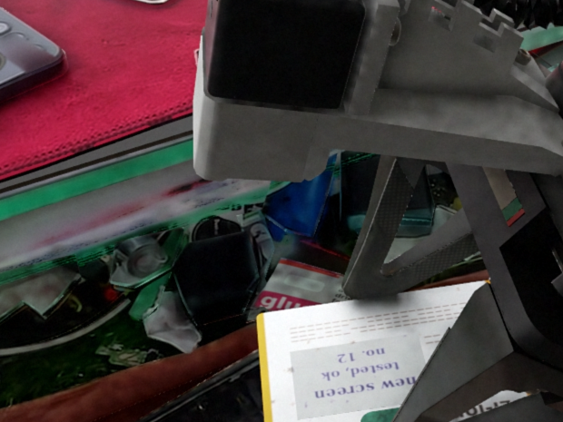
[request] distance camera the surface at x=337, y=139
[reply] 16.5 centimetres.
[request] Tell me which of the surface at x=211, y=162 and the surface at x=118, y=14 is more distant from the lens.
[reply] The surface at x=118, y=14.
[request] Where along the depth axis is the surface at x=251, y=310, counting from the camera?
[reply] 51.8 centimetres.
[request] Check whether the distance from the camera to the surface at x=132, y=40 exceeds 28 centimetres. (yes/no)
[reply] Yes.
[request] Find the distance between the surface at x=491, y=287 and the camera.
[reply] 16.9 centimetres.
[request] how far is the surface at x=337, y=139 from the surface at x=118, y=14 in real life
[reply] 28.7 centimetres.
[request] What's the depth of the surface at x=460, y=31 in this frame?
[reply] 16.4 centimetres.
